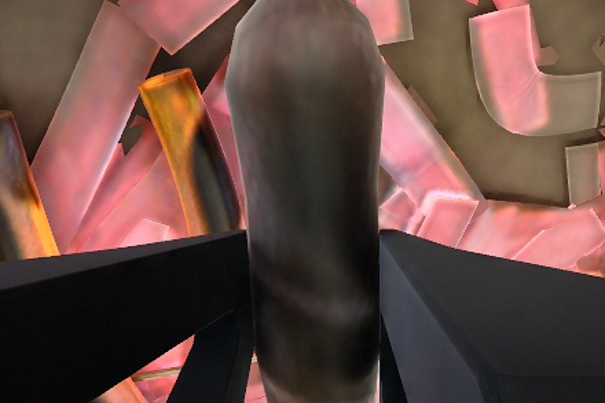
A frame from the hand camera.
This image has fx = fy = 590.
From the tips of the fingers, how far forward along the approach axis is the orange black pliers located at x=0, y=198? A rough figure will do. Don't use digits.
Four centimetres.
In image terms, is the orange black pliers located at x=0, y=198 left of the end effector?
Yes.
